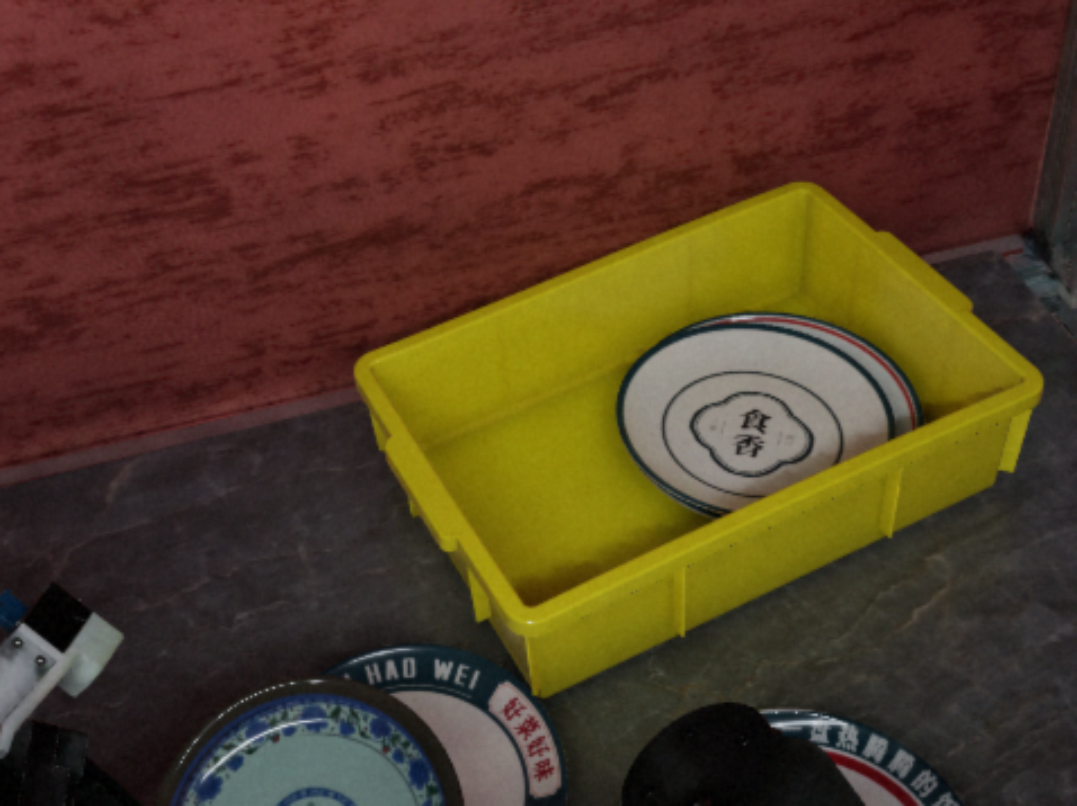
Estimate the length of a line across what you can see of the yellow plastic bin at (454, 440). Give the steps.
Real size: about 24.7 cm
Edges: (635, 245), (787, 582)
Size in pixels = sqrt((787 - 635)^2 + (582 - 245)^2) = 370 px
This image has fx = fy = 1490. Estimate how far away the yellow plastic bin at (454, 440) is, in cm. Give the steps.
Distance from the camera = focal length * real size / size in pixels = 1490 * 24.7 / 370 = 99.5 cm
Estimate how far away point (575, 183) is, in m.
1.043
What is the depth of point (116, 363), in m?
1.069
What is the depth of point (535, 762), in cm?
84.4
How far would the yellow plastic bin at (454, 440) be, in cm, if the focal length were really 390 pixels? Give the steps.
Distance from the camera = focal length * real size / size in pixels = 390 * 24.7 / 370 = 26.0 cm
